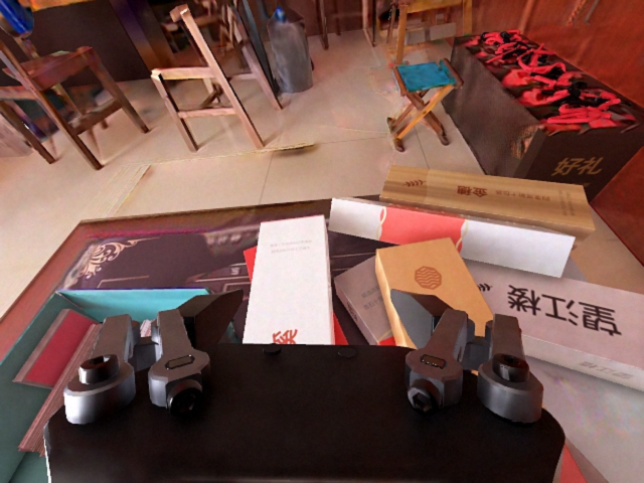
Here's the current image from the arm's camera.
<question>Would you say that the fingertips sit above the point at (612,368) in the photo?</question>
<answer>Yes.</answer>
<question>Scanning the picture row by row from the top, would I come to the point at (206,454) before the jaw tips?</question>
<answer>No.</answer>
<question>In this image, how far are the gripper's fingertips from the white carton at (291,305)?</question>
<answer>About 12.3 centimeters from the white carton at (291,305).</answer>
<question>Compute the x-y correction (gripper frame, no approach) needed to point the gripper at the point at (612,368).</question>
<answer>The alignment correction needed for the point at (612,368) in the gripper's own frame is 29.0 centimeters right and 10.4 centimeters down.</answer>
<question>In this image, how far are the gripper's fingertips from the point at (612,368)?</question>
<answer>About 31.9 centimeters from the point at (612,368).</answer>
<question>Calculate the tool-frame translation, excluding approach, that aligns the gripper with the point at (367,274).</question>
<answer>To line the gripper up with the point at (367,274) in its own frame, it should move 6.3 centimeters right and 3.1 centimeters down.</answer>
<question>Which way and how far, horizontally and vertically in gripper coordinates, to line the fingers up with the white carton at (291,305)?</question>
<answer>It's 3.0 centimeters left and 4.9 centimeters down in the gripper's frame.</answer>
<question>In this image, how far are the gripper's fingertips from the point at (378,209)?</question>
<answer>About 21.6 centimeters from the point at (378,209).</answer>
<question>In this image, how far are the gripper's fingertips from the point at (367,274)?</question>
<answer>About 18.8 centimeters from the point at (367,274).</answer>
